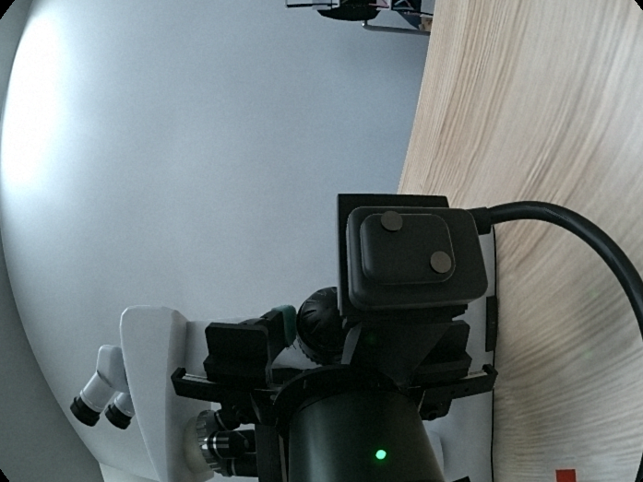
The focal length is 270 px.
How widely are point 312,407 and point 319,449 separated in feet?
0.064

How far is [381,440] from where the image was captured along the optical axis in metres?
0.068

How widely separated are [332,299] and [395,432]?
0.109 metres

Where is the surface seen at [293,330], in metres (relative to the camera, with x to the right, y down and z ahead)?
(-0.020, 0.063, 0.185)

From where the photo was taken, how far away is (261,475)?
0.423ft

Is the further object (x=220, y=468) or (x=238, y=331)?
(x=220, y=468)

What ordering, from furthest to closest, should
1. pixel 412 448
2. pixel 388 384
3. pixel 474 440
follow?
pixel 474 440, pixel 388 384, pixel 412 448

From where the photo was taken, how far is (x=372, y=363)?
0.309 feet

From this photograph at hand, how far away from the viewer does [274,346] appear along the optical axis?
163 millimetres

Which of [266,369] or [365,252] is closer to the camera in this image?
[365,252]

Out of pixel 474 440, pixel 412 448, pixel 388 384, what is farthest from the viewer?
pixel 474 440

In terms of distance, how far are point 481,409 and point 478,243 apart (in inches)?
7.19

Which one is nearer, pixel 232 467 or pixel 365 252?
pixel 365 252

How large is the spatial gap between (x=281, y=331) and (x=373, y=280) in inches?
4.85

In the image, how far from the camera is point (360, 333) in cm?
7.7

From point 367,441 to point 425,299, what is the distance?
0.049 m

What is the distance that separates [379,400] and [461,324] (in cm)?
5.5

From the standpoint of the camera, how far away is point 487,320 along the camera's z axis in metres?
0.173

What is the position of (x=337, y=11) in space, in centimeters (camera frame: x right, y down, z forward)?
(5.0, -76.9, 68.3)

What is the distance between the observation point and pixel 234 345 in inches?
4.49

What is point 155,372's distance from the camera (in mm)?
186

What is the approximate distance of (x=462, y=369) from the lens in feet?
0.351

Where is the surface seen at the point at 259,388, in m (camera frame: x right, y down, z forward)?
(-0.029, 0.068, 0.111)
